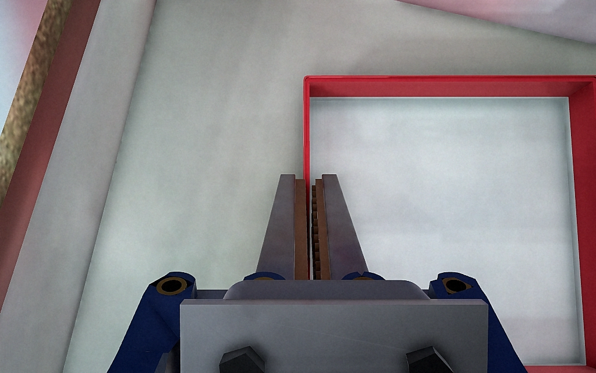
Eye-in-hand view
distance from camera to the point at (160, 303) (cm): 11.0
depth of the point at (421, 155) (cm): 19.2
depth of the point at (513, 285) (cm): 18.7
